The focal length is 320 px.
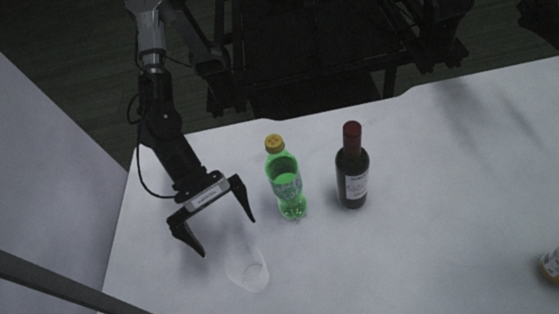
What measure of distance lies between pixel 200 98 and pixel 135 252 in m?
1.594

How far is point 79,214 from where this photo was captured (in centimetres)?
65.1

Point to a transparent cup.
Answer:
(250, 261)

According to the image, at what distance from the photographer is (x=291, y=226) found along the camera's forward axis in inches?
26.96

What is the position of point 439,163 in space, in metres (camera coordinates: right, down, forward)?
(0.347, 0.013, 0.713)

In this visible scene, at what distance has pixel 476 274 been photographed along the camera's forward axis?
576 mm

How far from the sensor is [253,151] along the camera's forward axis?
32.48 inches

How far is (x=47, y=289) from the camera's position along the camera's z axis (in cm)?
10.4

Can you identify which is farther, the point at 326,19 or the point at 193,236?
the point at 326,19

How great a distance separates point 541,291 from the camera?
54.7 cm

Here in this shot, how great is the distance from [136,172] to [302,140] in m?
0.464

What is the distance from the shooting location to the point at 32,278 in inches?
3.77

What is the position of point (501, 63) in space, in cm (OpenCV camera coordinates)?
(124.3, -52.7, 185.1)

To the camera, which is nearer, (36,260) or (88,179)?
(36,260)

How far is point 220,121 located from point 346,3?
3.547ft

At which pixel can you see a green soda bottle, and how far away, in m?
[278, 176], 0.553 m

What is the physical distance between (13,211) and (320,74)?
811 mm

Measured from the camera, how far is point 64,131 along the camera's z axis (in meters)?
0.655

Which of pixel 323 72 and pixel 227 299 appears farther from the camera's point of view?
pixel 323 72

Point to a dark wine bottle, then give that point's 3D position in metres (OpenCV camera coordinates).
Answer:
(350, 174), at (0.124, 0.031, 0.571)
